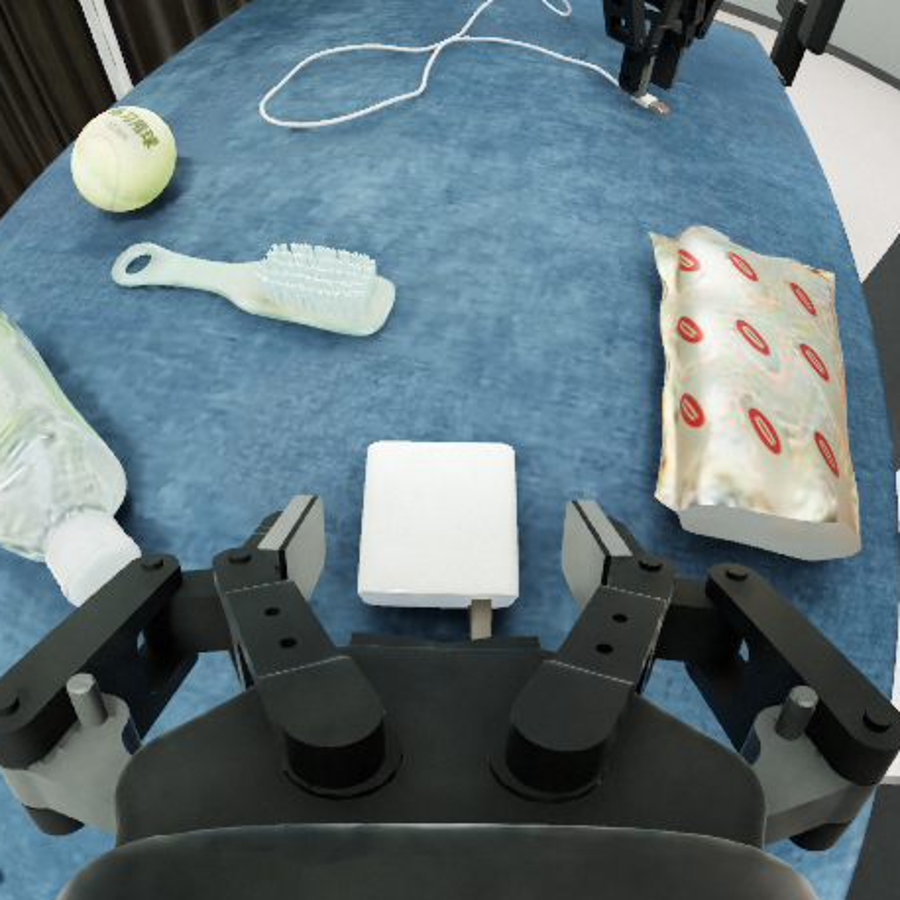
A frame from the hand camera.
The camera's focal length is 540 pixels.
<question>How do I reposition the tool tip sideways and up or down so it's aimed at the white charger block located at (411, 492)?</question>
<answer>Left: 0.4 in, up: 0.1 in</answer>
<question>How do I reposition the tool tip sideways and up or down so it's aimed at the brush located at (327, 283)?
(A) right: 1.9 in, down: 2.8 in
(B) left: 1.9 in, up: 2.8 in
(C) right: 1.9 in, up: 2.8 in
(D) left: 1.9 in, down: 2.8 in</question>
<answer>B</answer>
<question>How do I reposition the tool tip sideways and up or down so it's aimed at the clear bottle located at (16, 411)?
(A) left: 6.0 in, up: 1.3 in
(B) right: 6.0 in, up: 1.3 in
(C) left: 6.0 in, down: 1.3 in
(D) right: 6.0 in, down: 1.3 in</question>
<answer>A</answer>
<question>How do I reposition the tool tip sideways and up or down so it's aimed at the tennis ball located at (128, 160)?
(A) left: 6.7 in, up: 5.9 in
(B) right: 6.7 in, up: 5.9 in
(C) left: 6.7 in, down: 5.9 in
(D) right: 6.7 in, down: 5.9 in</question>
<answer>A</answer>
<question>How do I reposition the tool tip sideways and up or down so it's aimed at the spot at pixel (559, 130)?
(A) right: 3.0 in, down: 7.1 in
(B) left: 3.0 in, up: 7.1 in
(C) left: 3.0 in, down: 7.1 in
(D) right: 3.0 in, up: 7.1 in</question>
<answer>D</answer>
